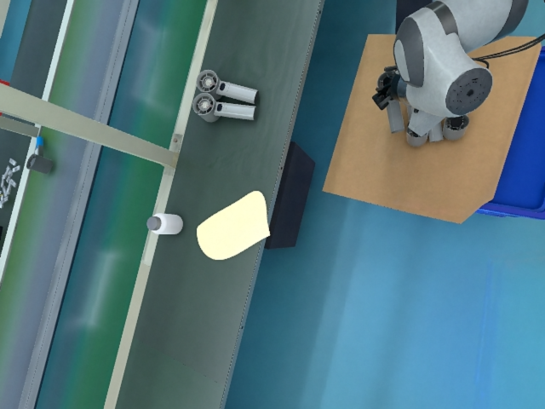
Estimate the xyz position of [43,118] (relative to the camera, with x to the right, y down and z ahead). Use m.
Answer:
(-0.394, -0.147, 0.475)

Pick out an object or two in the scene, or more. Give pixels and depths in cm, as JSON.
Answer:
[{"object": "bottle", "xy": [155, 223], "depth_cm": 67.0}, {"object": "flat cream sheet", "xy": [226, 225], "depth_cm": 69.7}, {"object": "handheld fan", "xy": [204, 105], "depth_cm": 69.7}]

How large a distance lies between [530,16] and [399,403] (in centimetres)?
165.5

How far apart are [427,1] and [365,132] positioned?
20.12 inches

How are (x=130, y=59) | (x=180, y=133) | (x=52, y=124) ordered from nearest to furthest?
(x=52, y=124) → (x=180, y=133) → (x=130, y=59)

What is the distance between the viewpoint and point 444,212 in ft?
2.59

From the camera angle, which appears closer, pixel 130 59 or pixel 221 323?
pixel 221 323

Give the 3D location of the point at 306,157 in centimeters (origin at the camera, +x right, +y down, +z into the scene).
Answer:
(15.5, -21.3, 124.1)

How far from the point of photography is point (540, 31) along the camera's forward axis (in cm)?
108.9

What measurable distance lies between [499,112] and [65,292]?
1.43m

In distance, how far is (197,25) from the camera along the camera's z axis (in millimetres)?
815

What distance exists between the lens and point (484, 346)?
1050 mm

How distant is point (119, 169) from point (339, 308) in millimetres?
1061

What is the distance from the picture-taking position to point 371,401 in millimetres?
1174

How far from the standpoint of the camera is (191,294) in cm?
71.5

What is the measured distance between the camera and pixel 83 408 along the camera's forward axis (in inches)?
32.28

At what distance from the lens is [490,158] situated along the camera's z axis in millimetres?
761

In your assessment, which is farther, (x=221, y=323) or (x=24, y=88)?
(x=24, y=88)
